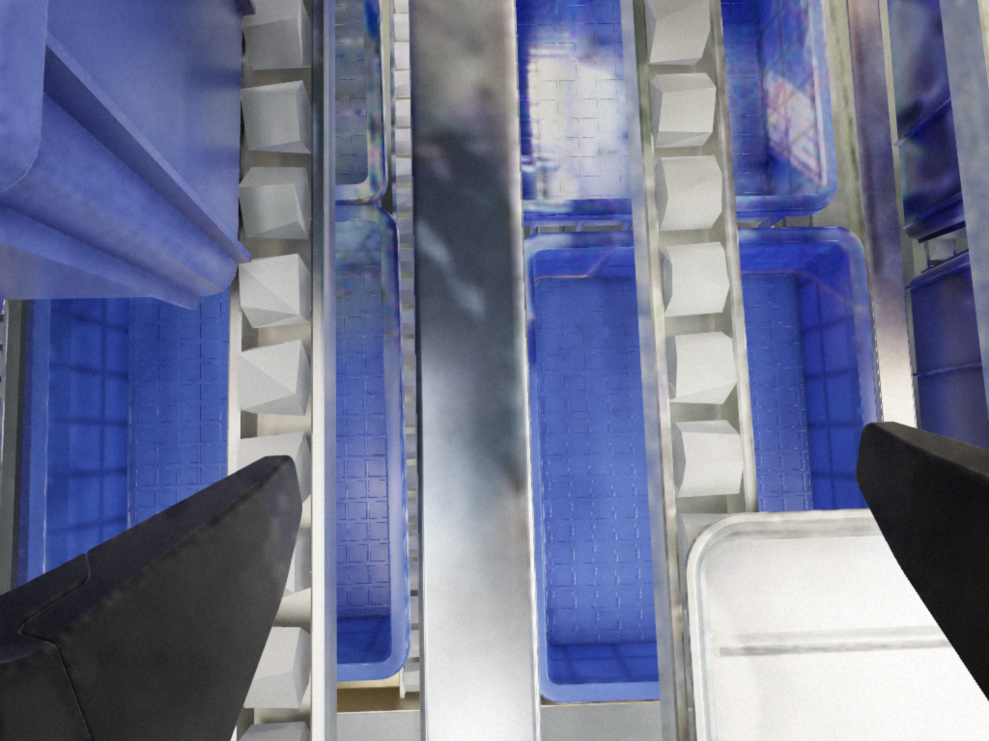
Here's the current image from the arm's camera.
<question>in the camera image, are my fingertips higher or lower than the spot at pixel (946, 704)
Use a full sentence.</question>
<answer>In the camera image, the fingertips appear higher than the spot at pixel (946, 704).</answer>
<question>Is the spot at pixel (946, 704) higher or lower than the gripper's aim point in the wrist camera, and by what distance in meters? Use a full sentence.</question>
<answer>To line the gripper up with the spot at pixel (946, 704) in its own frame, it must move 0.160 m down.</answer>
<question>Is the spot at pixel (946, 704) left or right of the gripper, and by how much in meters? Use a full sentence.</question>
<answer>The off-center distance of the spot at pixel (946, 704) from the gripper centerline is 0.156 m right.</answer>
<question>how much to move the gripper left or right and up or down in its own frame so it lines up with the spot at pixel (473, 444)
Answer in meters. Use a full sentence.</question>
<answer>The alignment correction needed for the spot at pixel (473, 444) in the gripper's own frame is 0.021 m left and 0.065 m down.</answer>
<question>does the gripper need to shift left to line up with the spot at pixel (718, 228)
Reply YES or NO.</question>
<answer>NO</answer>
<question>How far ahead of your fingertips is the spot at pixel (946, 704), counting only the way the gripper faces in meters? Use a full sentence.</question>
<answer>Counting only the direction the gripper points, the spot at pixel (946, 704) is ahead of the jaw tips by 0.104 m.</answer>
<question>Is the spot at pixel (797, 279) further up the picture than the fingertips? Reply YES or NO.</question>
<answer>YES.</answer>
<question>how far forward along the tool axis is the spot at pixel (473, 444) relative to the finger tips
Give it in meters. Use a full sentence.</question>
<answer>Moving straight along its axis, the tool tip reaches the level of the spot at pixel (473, 444) after 0.132 m.</answer>
